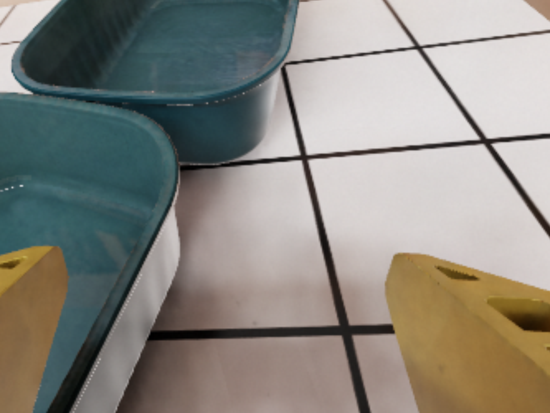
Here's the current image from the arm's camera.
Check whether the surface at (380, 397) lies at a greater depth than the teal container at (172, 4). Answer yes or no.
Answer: No.
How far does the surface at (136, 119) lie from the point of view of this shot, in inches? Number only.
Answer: 6.3
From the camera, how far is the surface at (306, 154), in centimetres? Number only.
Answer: 24.3
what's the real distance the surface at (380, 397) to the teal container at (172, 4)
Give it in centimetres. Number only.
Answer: 35.5
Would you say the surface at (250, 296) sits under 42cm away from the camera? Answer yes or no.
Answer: Yes.
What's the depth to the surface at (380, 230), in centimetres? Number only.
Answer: 21.3
